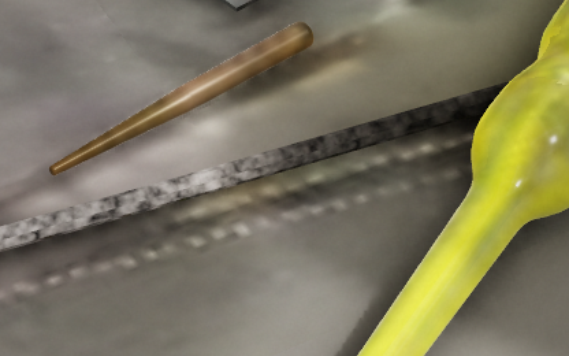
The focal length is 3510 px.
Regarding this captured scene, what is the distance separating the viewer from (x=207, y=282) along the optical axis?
1.202 ft

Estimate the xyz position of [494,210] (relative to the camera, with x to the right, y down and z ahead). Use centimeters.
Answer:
(2.1, 0.3, 35.8)

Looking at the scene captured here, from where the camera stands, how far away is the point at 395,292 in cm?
36.5

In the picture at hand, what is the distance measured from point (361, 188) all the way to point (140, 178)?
2.4 centimetres

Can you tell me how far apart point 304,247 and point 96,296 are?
2.3cm

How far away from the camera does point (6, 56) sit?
38.6 cm

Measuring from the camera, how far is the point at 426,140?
15.00 inches

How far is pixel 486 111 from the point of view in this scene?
0.367 m

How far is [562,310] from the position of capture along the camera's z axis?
1.191 feet

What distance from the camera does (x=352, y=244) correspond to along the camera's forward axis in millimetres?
370

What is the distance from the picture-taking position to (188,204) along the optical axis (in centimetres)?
37.4

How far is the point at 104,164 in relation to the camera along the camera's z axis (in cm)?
37.4

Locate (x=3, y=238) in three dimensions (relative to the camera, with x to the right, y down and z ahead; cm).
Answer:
(-2.9, 0.6, 36.7)

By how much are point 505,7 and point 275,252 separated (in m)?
0.043

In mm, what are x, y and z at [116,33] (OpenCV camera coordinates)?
(-18, -16, 388)
